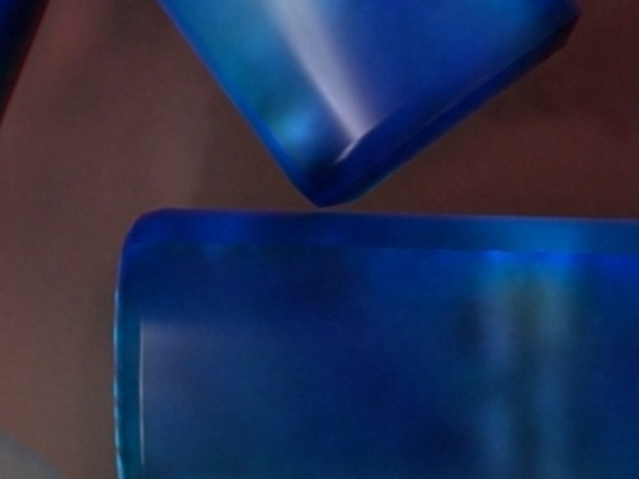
The distance from the small blue cylinder at (468, 383) to the spot at (234, 290) is 2.6 cm.
Seen from the camera, the spot at (234, 290) lies at a depth of 17.2 cm.
The small blue cylinder at (468, 383) appears at a camera distance of 16.8 cm.
The z-distance from the camera to the spot at (625, 290) is 16.5 cm.
The photo places the spot at (472, 322) at a depth of 16.7 cm.
The estimated depth of the spot at (297, 128) from the camera is 17.0 cm.
